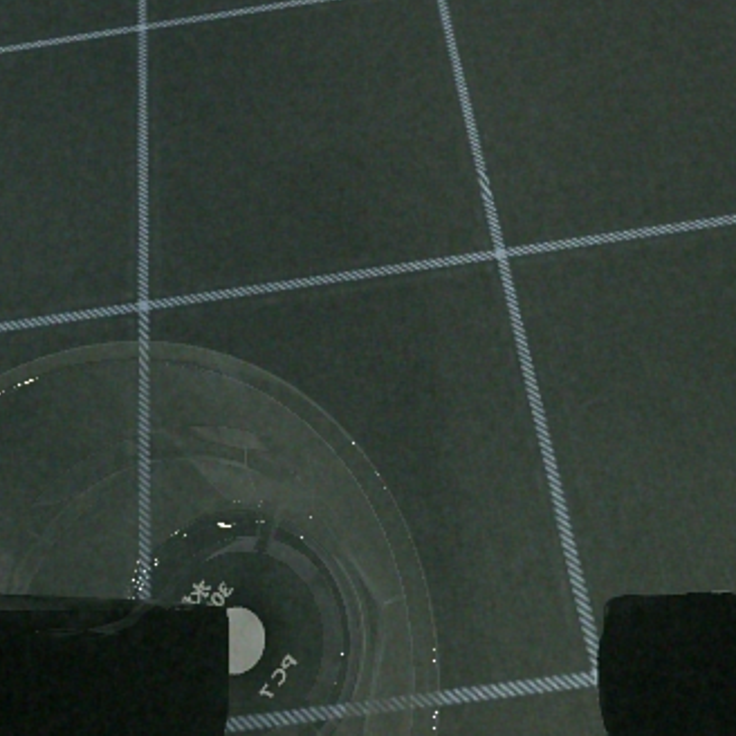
Check: pixel (449, 618) lies to the left of the end effector? Yes or no?
no
How far is pixel (692, 61) displaced vertically from the end effector's aim, in the end effector frame? Use a full sentence.
For the arm to point straight at pixel (692, 61), its up/down shift in the gripper's own frame is 5.2 cm up.
Relative to my fingertips, how far to the side is pixel (434, 252)? Use a full sentence.
Laterally, pixel (434, 252) lies away from the gripper tips by 1.9 cm to the right.
Relative to the gripper, is pixel (692, 61) on the left? Yes or no?
no
How far does the hand need to go straight ahead to be even with pixel (449, 618)? Use a full sentence.
The forward offset of pixel (449, 618) from the gripper's fingertips along the gripper's axis is 7.4 cm.
